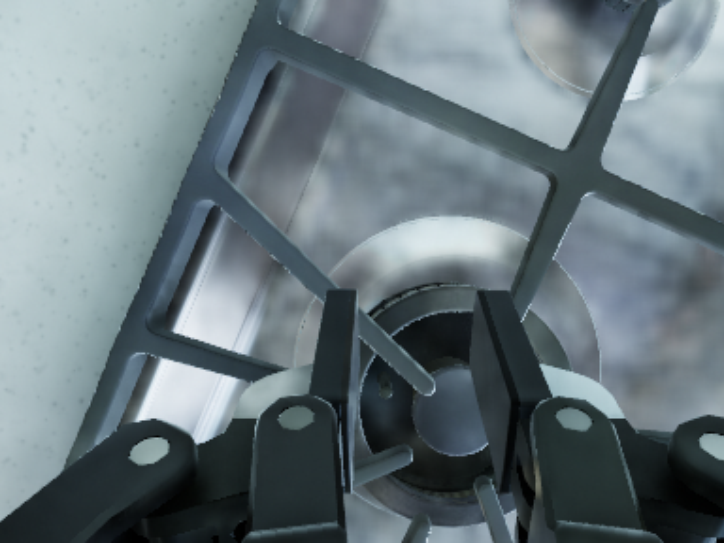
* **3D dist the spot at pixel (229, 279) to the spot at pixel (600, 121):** 18.1 centimeters
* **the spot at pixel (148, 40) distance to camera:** 26.5 centimeters
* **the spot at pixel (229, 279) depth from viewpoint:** 27.5 centimeters
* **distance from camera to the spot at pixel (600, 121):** 22.3 centimeters
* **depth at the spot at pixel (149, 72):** 26.5 centimeters
